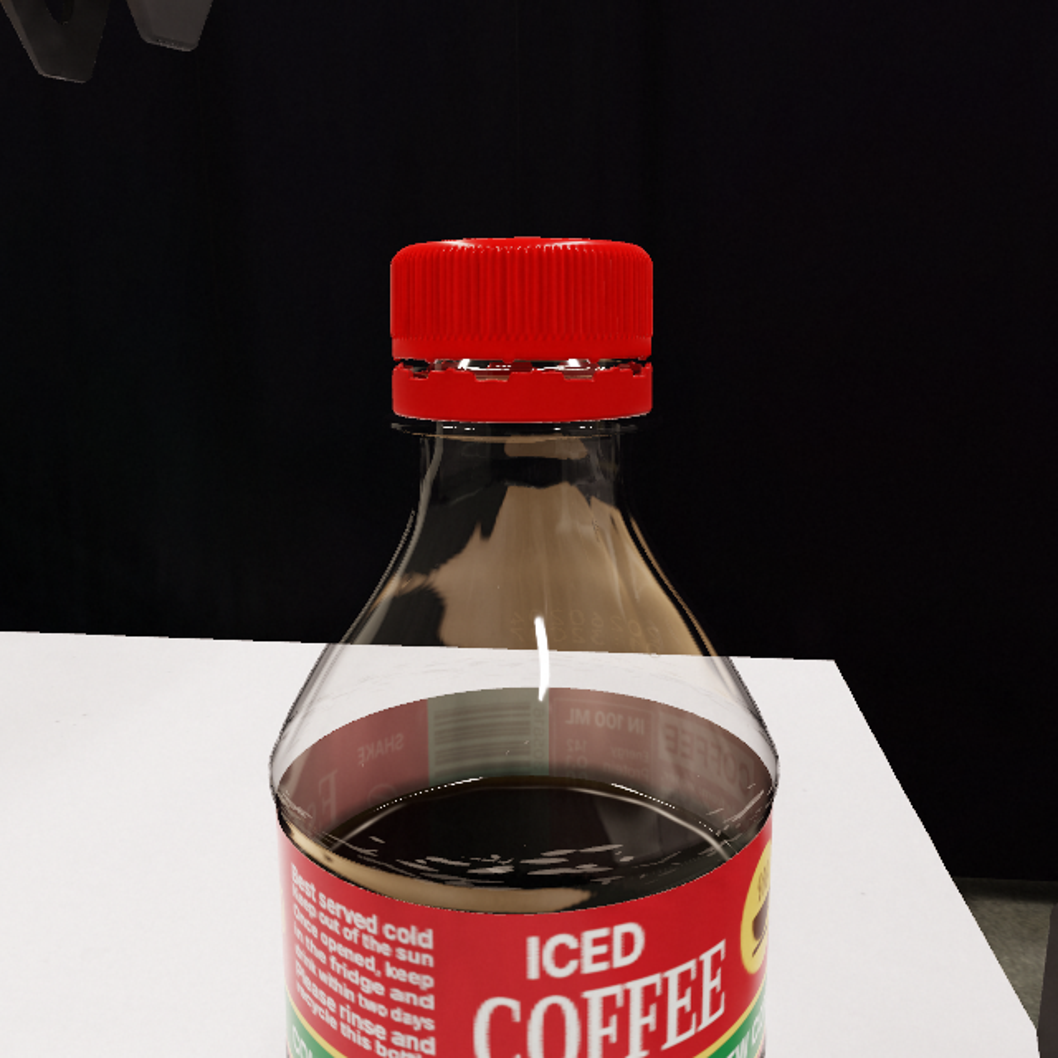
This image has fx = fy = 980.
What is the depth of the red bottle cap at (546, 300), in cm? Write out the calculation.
Real span ≈ 2.8 cm
Opposite edges: (390, 300), (652, 300)
Apparent span = 652 − 390 = 262 px
Depth = focal length × real span / apparent span = 980 × 2.8 / 262 = 10.5 cm
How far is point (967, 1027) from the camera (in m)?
0.218
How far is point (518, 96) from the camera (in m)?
1.256
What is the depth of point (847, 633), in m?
1.351
